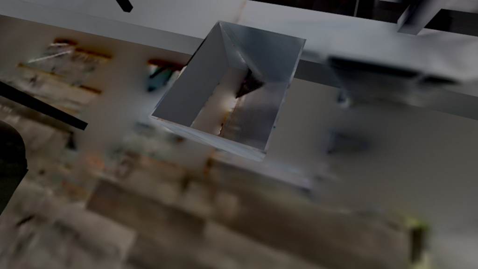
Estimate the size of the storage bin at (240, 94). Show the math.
True size ≈ 37.8 cm
Edge pixels: (204, 144), (245, 26)
Size in the image = sqrt((245 - 204)^2 + (144 - 26)^2) = 125 px
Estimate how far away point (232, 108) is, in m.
0.709
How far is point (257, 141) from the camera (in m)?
0.657
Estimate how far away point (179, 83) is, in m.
0.562
